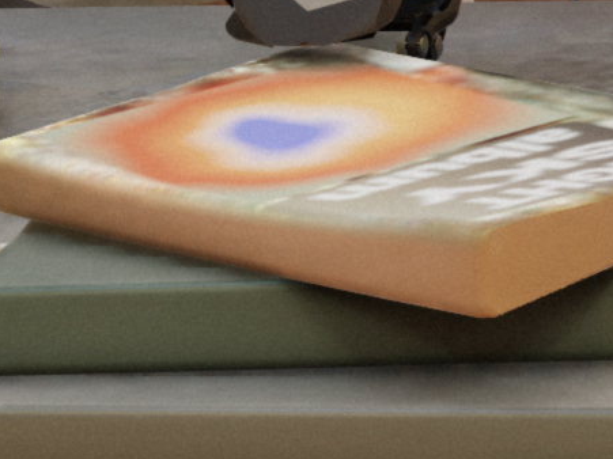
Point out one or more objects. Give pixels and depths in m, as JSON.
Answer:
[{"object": "night sky album book", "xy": [408, 148], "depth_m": 1.623}]

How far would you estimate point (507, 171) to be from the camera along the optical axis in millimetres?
1579

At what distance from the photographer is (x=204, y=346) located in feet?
5.168

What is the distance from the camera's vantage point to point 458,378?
155.4 cm

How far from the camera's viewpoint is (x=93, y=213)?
1.628 meters

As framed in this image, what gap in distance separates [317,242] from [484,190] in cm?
5.4

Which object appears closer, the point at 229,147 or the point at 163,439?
the point at 163,439

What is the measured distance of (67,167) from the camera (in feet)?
5.369

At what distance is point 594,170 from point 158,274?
142 mm

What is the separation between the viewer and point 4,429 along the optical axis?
5.105 ft

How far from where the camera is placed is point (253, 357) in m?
1.574

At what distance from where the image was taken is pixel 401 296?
1.530m

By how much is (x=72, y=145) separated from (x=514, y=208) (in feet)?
0.636

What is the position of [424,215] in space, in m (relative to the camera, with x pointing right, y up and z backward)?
(0.036, 0.004, -1.530)

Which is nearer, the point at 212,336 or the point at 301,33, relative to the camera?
the point at 212,336

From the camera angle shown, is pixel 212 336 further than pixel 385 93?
No

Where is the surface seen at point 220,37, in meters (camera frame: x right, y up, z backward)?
(-0.035, 0.079, -2.070)

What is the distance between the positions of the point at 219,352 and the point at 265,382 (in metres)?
0.021
